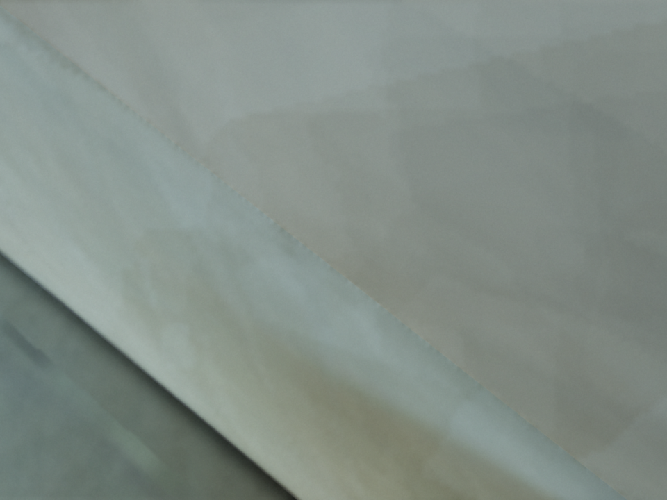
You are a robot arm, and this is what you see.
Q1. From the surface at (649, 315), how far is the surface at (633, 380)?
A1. My estimate is 1.0 cm.

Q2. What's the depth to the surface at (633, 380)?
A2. 7.8 cm, roughly.

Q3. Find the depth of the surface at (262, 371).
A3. I'd estimate 22.6 cm.

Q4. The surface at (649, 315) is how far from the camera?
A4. Close to 7.0 cm.

